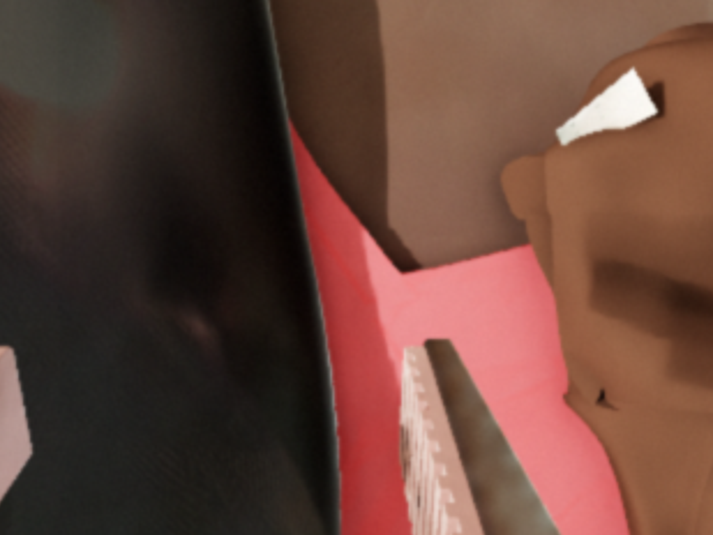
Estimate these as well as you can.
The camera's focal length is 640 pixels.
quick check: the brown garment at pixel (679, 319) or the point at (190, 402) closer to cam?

The point at (190, 402).

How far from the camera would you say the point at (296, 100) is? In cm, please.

26.3cm.

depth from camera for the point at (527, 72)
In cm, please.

31.5cm.

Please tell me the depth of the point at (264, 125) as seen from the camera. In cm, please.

22.7cm.

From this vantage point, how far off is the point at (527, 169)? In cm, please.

29.4cm.

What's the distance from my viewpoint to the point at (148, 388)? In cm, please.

20.8cm.

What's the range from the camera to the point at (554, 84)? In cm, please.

32.2cm.

